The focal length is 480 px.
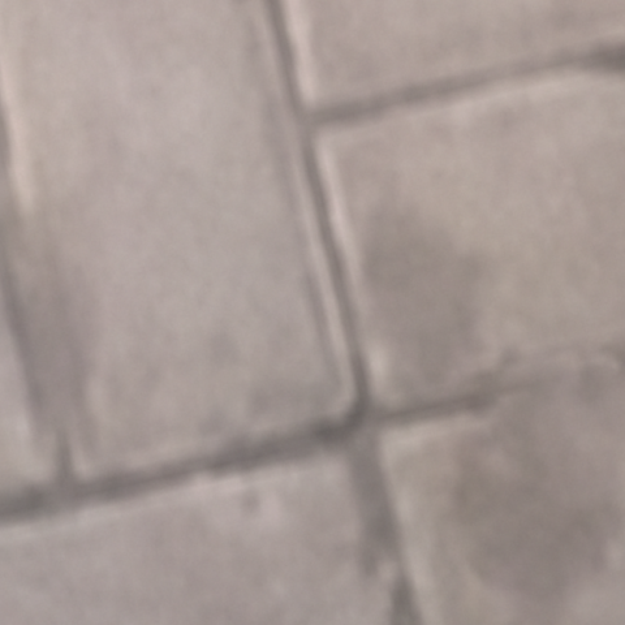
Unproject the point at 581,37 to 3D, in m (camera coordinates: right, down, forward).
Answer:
(0.091, -0.082, 0.185)

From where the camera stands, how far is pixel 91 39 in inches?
7.87

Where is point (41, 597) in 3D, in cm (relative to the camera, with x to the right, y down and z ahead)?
(-8.9, 9.6, 14.0)

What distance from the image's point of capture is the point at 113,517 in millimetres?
146

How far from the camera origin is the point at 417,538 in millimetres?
136

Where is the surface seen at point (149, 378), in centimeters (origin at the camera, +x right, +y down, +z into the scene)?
(-5.3, 2.7, 16.0)

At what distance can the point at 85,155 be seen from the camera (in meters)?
0.19

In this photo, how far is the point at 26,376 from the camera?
0.538 ft

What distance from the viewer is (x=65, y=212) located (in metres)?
0.18

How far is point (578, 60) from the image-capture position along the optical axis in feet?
0.60

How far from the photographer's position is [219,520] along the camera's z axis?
14.3cm

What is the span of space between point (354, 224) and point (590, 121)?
8.4cm

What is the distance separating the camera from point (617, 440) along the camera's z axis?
0.14 metres
